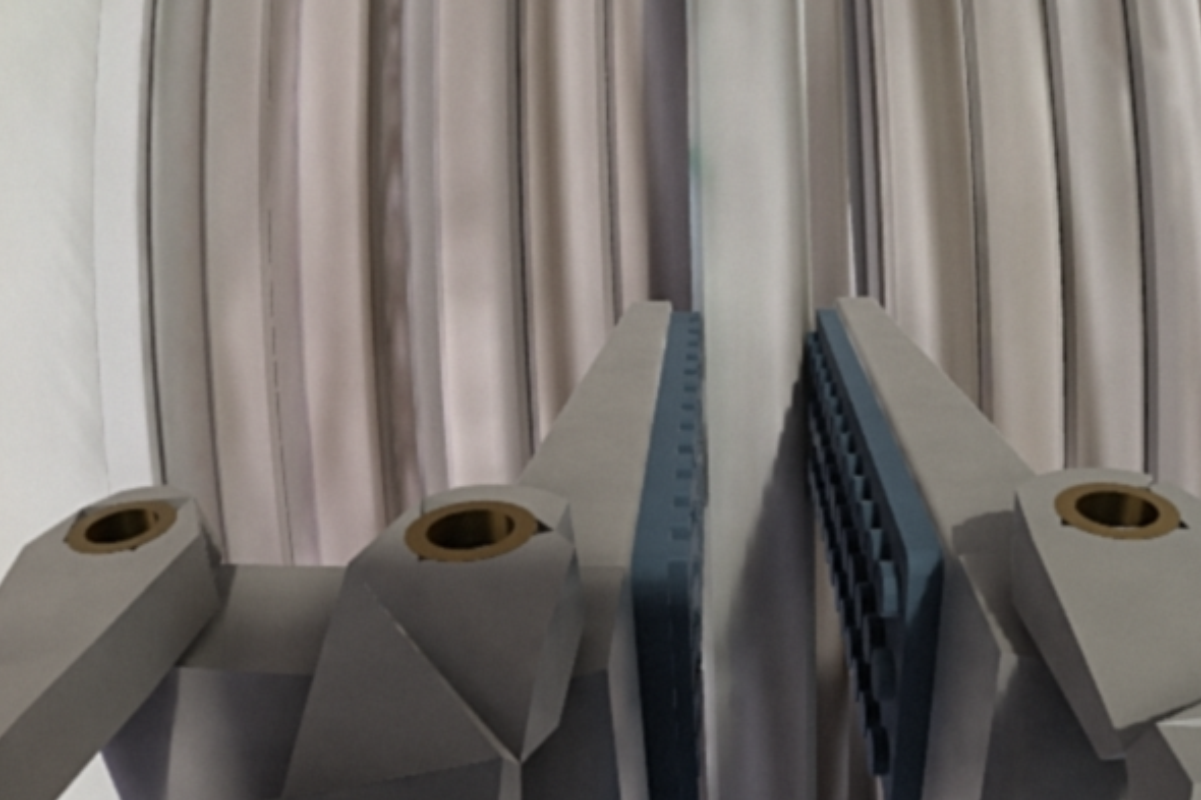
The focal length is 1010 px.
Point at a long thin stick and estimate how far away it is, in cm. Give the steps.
Location: (725, 1)
Edges: (692, 268), (809, 265)
Apparent size = √((809 - 692)² + (268 - 265)²) = 117 px
True size ≈ 1.2 cm
Depth = focal length × true size / apparent size = 1010 × 1.2 / 117 = 10.4 cm
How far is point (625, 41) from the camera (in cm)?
13.4
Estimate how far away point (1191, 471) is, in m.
0.139
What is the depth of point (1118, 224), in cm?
13.6
